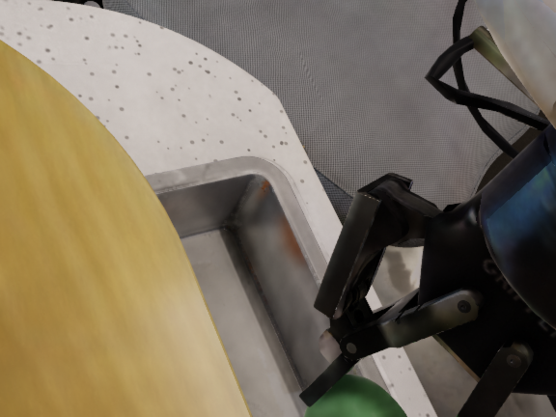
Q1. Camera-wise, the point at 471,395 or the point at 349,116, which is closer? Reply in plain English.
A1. That's the point at 471,395.

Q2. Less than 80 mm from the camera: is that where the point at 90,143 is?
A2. no

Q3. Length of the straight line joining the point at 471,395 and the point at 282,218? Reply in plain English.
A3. About 263 mm apart.

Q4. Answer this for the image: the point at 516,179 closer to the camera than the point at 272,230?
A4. yes

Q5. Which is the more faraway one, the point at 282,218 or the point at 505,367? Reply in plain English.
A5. I'd go with the point at 282,218.

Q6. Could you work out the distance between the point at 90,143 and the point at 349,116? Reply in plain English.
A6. 549 mm or so.

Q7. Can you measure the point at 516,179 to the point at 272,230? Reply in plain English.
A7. It's about 302 mm.

